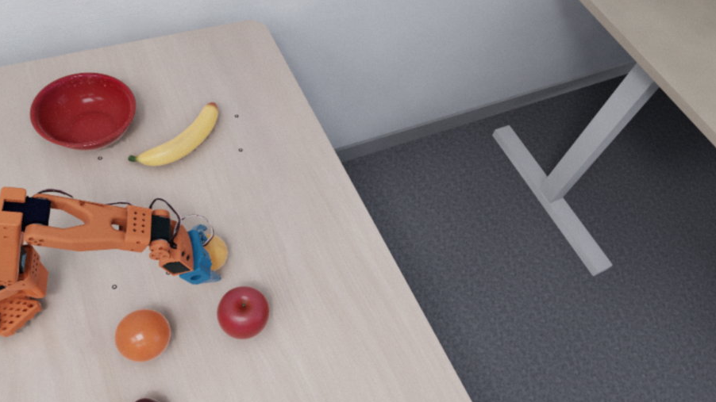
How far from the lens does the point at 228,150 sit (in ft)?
3.283

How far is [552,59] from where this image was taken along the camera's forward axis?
2.023 m

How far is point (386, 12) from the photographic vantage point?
1.415m

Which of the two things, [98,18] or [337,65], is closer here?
[98,18]

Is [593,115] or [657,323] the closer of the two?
[657,323]

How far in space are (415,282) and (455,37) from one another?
774mm

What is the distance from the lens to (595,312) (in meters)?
1.766

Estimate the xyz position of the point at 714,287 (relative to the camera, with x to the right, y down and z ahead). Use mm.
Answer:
(1267, 307, 1885)

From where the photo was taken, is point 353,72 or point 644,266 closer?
point 353,72

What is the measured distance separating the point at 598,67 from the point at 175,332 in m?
2.086

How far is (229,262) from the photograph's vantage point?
887 millimetres

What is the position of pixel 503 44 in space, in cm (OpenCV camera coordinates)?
(48.7, -52.3, 179.1)

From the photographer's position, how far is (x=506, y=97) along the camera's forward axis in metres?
2.113

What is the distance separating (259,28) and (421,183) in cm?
93.1

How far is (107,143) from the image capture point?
36.79 inches

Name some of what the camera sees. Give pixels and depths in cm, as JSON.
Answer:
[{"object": "yellow banana", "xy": [210, 117], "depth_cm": 99.5}, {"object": "red apple", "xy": [235, 317], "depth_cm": 77.0}, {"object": "orange fruit", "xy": [135, 329], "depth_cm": 74.1}, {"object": "red bowl", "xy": [105, 118], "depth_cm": 99.5}]

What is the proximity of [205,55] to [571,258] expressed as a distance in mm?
1386

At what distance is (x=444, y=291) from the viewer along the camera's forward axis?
1729 mm
